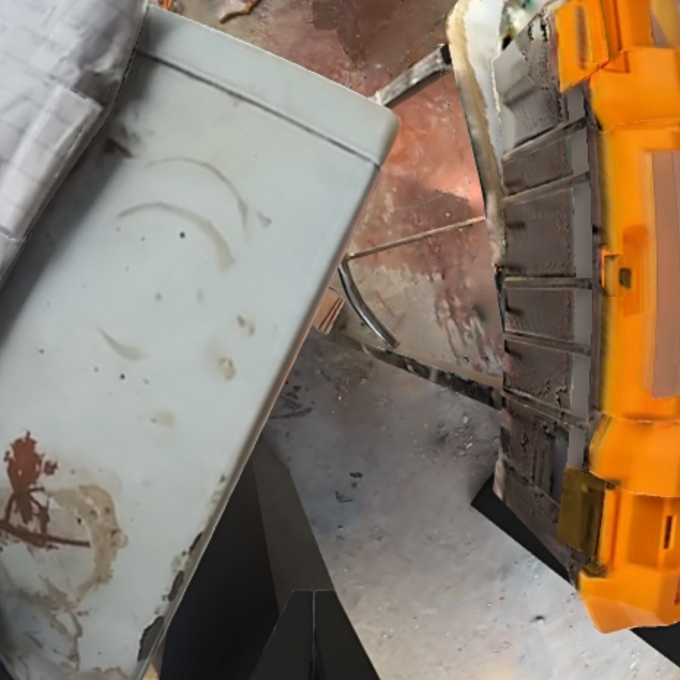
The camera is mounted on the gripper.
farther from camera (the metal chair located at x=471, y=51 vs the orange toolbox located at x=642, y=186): metal chair
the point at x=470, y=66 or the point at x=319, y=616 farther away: point at x=470, y=66
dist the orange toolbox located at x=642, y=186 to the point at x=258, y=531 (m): 0.517
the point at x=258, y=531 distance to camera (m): 0.606
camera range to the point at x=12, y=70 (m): 0.176
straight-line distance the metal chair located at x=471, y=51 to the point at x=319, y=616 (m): 0.434
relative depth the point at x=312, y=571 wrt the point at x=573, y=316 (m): 0.312
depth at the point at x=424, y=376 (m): 0.684
